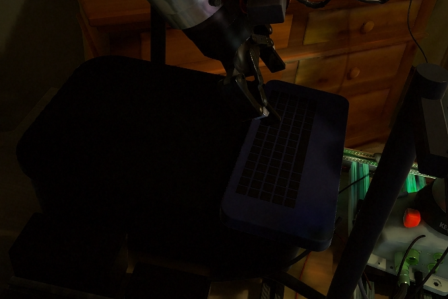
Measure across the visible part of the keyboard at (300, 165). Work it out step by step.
Actual span ≈ 17.0 cm
Opposite edges: (240, 149), (340, 177)
Span in pixels = √((340 − 240)² + (177 − 149)²) = 104 px
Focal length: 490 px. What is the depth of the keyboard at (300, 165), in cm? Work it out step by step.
Depth = focal length × actual span / span in pixels = 490 × 17.0 / 104 = 80.1 cm
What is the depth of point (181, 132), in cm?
87.3
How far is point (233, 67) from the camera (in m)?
0.551
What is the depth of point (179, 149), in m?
0.838
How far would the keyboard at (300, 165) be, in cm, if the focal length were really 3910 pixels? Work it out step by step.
Depth = focal length × actual span / span in pixels = 3910 × 17.0 / 104 = 639.1 cm
